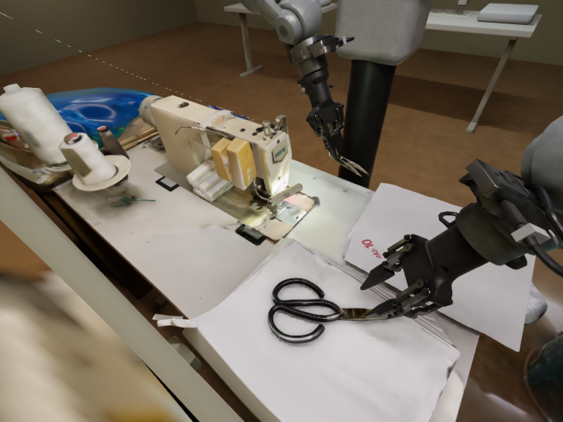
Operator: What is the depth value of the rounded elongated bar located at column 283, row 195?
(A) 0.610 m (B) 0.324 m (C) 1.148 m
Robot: A
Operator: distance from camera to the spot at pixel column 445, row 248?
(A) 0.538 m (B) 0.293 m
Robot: B
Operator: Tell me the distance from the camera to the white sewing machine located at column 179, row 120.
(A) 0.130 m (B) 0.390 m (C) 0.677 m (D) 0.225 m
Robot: C
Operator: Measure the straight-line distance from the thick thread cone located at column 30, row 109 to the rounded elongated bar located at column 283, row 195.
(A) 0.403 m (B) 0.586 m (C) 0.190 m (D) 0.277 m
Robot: B
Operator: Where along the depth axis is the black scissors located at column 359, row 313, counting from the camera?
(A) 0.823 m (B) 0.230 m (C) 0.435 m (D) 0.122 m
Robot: C
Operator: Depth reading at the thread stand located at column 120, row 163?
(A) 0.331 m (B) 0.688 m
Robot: B
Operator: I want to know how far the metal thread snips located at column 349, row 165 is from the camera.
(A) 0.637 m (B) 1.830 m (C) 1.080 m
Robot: A
